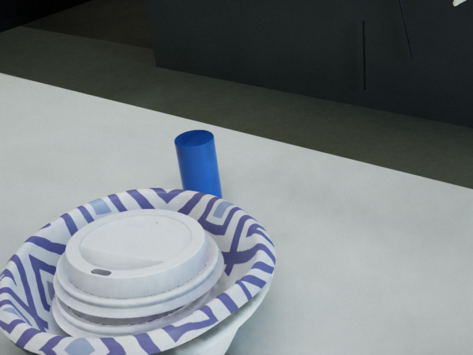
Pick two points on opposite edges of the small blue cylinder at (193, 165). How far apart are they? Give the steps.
Actual size ≈ 2.9 cm
Opposite edges: (179, 168), (217, 162)
Apparent size = √((217 - 179)² + (168 - 162)²) = 38 px
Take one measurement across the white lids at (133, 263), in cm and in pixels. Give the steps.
Actual size ≈ 9.0 cm
Opposite edges: (53, 280), (217, 247)
Apparent size = √((217 - 53)² + (280 - 247)²) = 167 px
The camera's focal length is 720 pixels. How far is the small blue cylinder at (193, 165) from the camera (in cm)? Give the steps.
Depth = focal length × actual size / apparent size = 720 × 2.9 / 38 = 54.9 cm
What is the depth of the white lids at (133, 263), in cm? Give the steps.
Depth = focal length × actual size / apparent size = 720 × 9.0 / 167 = 38.8 cm
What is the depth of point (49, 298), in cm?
41.0
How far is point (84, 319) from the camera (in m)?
0.371
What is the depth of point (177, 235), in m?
0.394
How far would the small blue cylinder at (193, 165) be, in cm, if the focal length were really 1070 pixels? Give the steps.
Depth = focal length × actual size / apparent size = 1070 × 2.9 / 38 = 81.7 cm
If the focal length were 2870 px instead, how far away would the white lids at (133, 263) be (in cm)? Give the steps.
Depth = focal length × actual size / apparent size = 2870 × 9.0 / 167 = 154.7 cm
